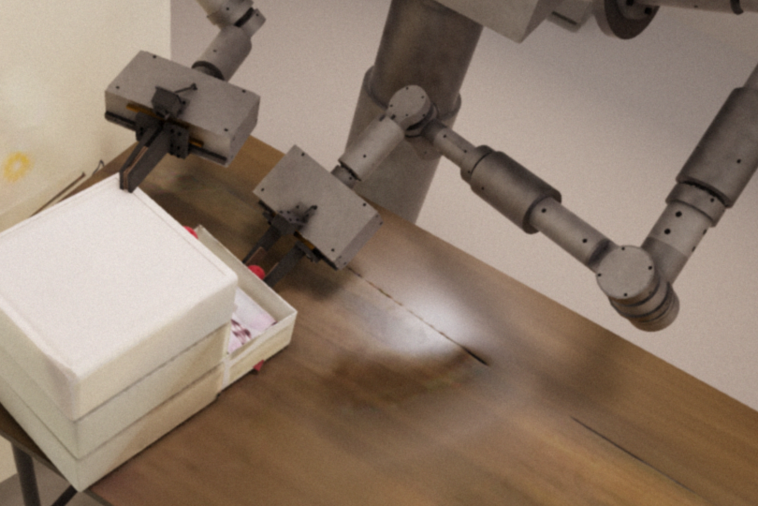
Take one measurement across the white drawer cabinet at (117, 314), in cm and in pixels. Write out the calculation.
Actual size ≈ 27.6 cm
Edges: (45, 209), (188, 417)
Size in the image = sqrt((188 - 45)^2 + (417 - 209)^2) = 252 px
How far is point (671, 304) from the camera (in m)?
0.901
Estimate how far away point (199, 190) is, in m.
1.187
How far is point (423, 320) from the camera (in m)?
1.111
